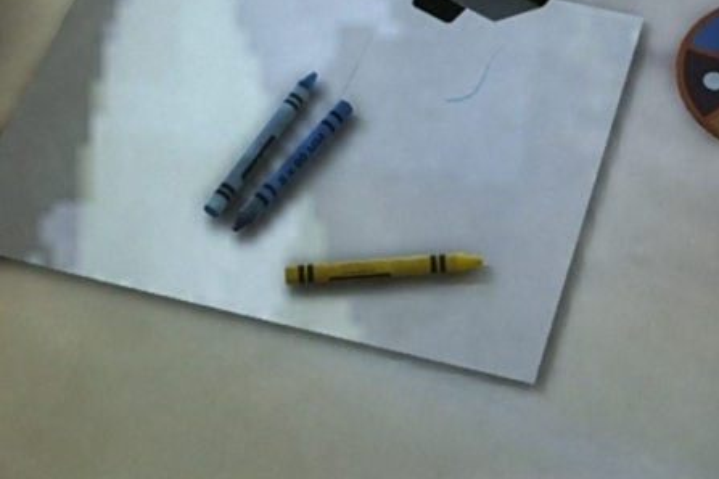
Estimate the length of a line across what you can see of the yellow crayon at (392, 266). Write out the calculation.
Physical size ≈ 9.0 cm
Edges: (284, 275), (482, 260)
Size in the image = √((482 - 284)² + (275 - 260)²) = 199 px
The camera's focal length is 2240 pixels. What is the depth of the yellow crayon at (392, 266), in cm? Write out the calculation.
Distance = focal length · physical size / size in the image = 2240 · 9.0 / 199 = 101.3 cm
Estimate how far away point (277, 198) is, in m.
1.05
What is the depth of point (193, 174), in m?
1.06
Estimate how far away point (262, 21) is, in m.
1.12
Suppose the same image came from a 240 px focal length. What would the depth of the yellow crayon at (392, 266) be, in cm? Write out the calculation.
Distance = focal length · physical size / size in the image = 240 · 9.0 / 199 = 10.9 cm
